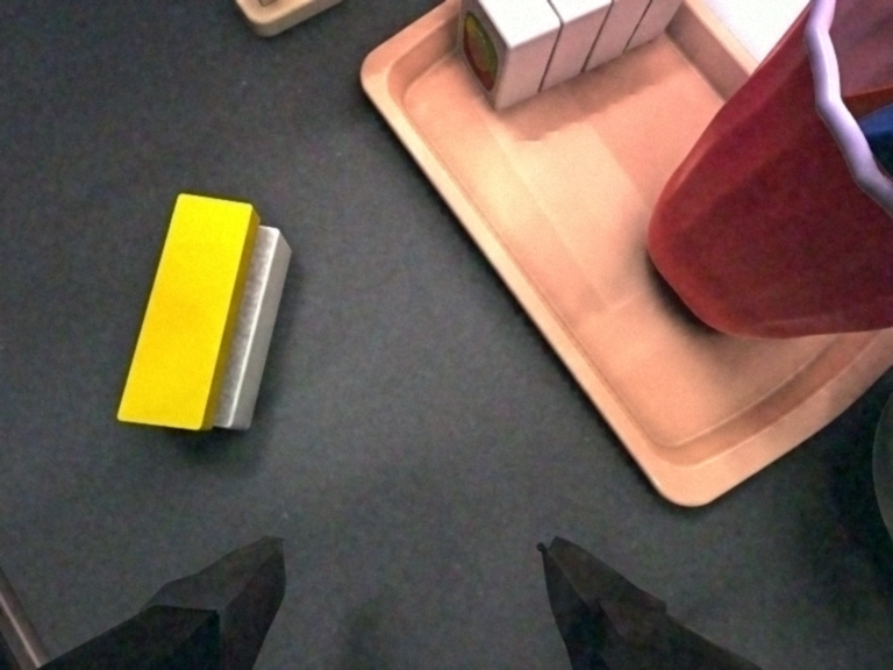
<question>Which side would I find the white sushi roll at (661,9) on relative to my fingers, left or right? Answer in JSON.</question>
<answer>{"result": "right"}</answer>
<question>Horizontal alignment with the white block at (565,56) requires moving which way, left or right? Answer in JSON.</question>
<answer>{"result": "right"}</answer>
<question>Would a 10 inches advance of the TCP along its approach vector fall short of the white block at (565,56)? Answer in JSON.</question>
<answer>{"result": false}</answer>
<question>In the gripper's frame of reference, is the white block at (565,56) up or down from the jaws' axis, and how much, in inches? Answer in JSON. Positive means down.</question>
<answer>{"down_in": -4.7}</answer>
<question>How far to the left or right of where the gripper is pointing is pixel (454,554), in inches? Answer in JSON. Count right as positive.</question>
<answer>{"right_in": 0.4}</answer>
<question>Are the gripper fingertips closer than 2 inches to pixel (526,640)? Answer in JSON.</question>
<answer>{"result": false}</answer>
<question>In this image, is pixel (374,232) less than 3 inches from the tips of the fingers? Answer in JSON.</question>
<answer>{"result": false}</answer>
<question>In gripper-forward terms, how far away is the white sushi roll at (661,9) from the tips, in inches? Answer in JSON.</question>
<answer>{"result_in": 5.8}</answer>
